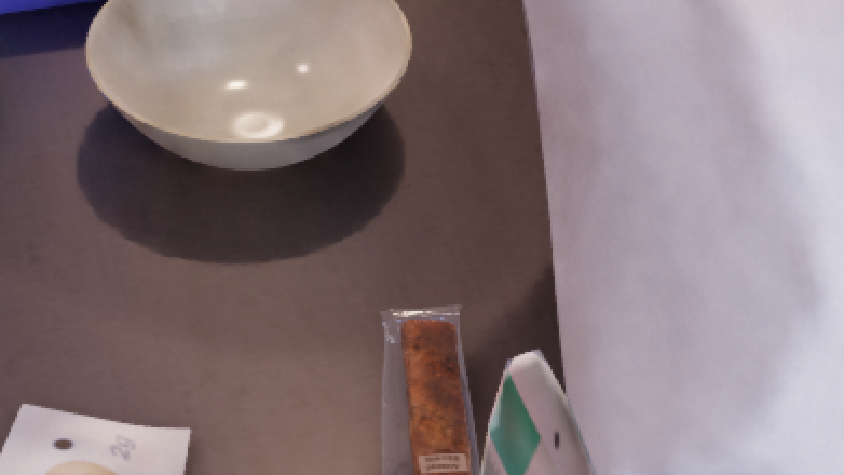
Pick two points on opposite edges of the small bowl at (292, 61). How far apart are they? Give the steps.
Real size ~ 16.4 cm
Edges: (86, 60), (410, 60)
Apparent size = 410 - 86 = 324 px
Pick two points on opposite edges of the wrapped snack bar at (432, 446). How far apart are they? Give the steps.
Real size ~ 4.3 cm
Edges: (382, 446), (476, 446)
Apparent size = 476 - 382 = 94 px
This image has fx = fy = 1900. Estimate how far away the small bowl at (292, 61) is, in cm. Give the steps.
Depth = focal length * real size / apparent size = 1900 * 16.4 / 324 = 96.2 cm
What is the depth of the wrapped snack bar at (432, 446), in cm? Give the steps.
Depth = focal length * real size / apparent size = 1900 * 4.3 / 94 = 86.9 cm
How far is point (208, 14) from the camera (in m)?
1.034
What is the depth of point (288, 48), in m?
1.036
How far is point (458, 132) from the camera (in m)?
1.013
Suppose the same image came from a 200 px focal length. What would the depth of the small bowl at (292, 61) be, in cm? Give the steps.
Depth = focal length * real size / apparent size = 200 * 16.4 / 324 = 10.1 cm
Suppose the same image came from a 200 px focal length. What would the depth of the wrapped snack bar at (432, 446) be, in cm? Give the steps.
Depth = focal length * real size / apparent size = 200 * 4.3 / 94 = 9.1 cm
